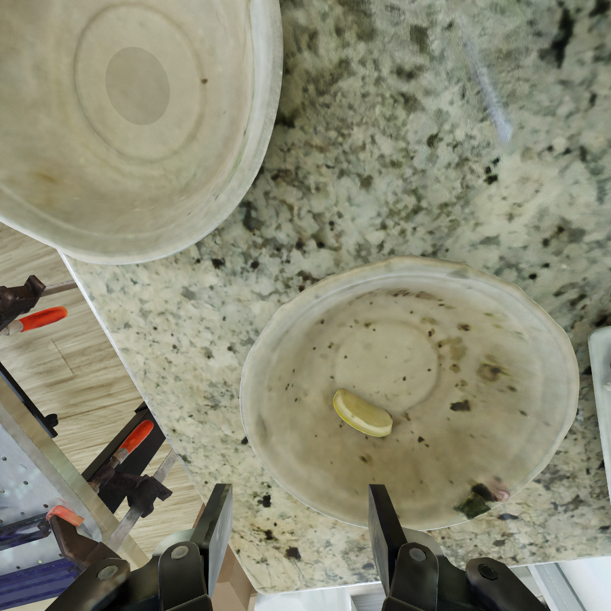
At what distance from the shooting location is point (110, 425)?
1.506 m

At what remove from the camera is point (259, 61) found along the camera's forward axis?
0.502 feet

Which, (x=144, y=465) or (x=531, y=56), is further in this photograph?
(x=144, y=465)

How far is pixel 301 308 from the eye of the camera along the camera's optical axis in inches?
7.20

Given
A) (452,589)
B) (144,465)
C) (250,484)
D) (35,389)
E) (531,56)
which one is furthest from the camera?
(35,389)

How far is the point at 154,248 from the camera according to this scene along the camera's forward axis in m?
0.180

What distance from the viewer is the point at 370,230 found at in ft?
0.729

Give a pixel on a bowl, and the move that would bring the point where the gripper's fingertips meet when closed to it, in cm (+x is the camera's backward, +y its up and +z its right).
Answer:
[450, 331], offset (-8.9, 7.1, 11.2)

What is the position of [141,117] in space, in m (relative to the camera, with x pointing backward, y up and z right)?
(-0.208, 0.125, -0.108)

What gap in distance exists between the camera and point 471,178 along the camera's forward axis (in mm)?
206

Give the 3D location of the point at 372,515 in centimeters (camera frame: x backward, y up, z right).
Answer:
(-13.4, -8.9, 2.9)

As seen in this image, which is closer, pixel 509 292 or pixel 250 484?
pixel 509 292

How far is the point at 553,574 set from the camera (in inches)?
49.85

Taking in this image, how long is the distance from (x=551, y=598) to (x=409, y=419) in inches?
64.49

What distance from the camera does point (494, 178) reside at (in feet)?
0.671

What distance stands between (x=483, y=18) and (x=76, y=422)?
194.4 cm

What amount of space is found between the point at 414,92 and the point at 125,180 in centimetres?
20.1

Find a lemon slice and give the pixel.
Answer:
[351,407]

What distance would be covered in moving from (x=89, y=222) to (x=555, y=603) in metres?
1.887
